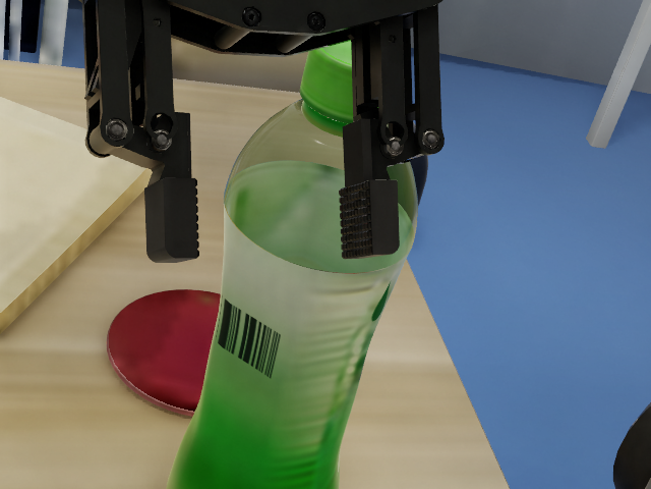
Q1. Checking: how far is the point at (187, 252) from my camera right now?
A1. 246 mm

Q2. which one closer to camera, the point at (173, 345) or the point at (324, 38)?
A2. the point at (324, 38)

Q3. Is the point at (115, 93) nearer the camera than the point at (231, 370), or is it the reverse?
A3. the point at (115, 93)

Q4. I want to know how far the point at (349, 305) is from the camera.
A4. 345 mm

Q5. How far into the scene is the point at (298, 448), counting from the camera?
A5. 380 mm

